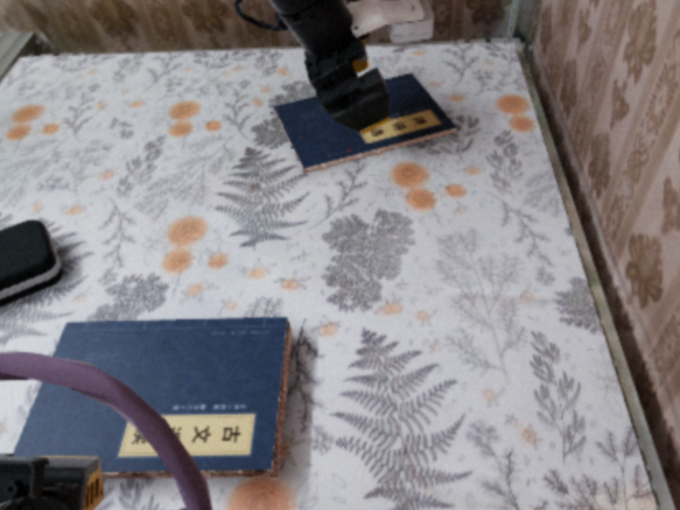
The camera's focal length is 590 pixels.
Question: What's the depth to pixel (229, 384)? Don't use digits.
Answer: Forty-five centimetres

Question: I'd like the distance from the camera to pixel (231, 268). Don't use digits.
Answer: Fifty-seven centimetres

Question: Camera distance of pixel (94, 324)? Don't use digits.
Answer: Fifty centimetres

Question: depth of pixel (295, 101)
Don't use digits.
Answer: Seventy-three centimetres

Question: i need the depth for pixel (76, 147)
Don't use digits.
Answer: Seventy-one centimetres

